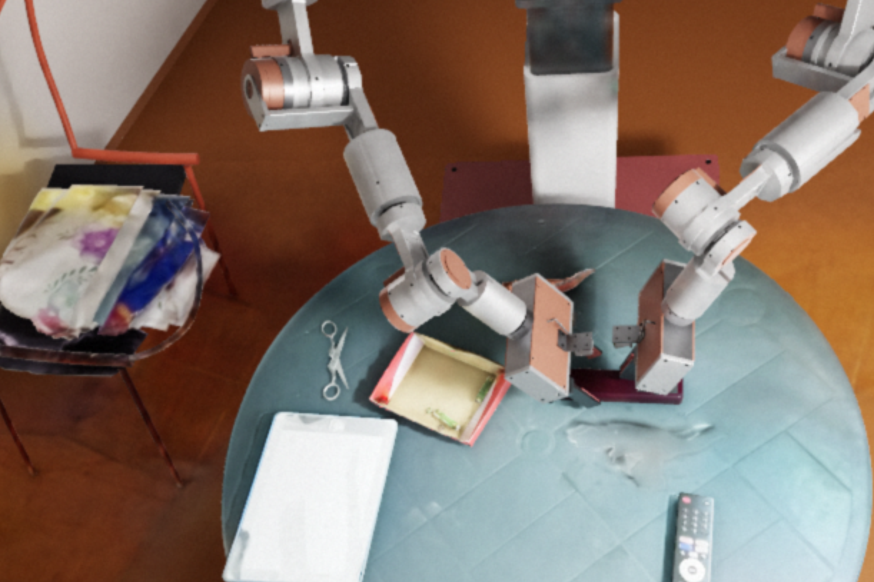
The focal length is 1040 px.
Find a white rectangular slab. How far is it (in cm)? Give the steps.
Position in the image: (316, 505)
Endpoints: (251, 487), (377, 516)
Span in the image = sqrt((377 - 251)^2 + (516 - 487)^2) = 129 px
Real span ≈ 19.0 cm
Depth = focal length * real span / span in the image = 1040 * 19.0 / 129 = 153.2 cm
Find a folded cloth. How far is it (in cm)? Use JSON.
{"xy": [155, 235], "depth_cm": 214.6}
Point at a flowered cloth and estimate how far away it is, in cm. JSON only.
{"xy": [95, 215], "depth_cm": 210.9}
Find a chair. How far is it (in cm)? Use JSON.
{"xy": [165, 173], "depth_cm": 237.9}
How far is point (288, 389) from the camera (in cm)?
157.7
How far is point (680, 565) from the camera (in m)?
1.329
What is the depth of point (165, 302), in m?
2.134
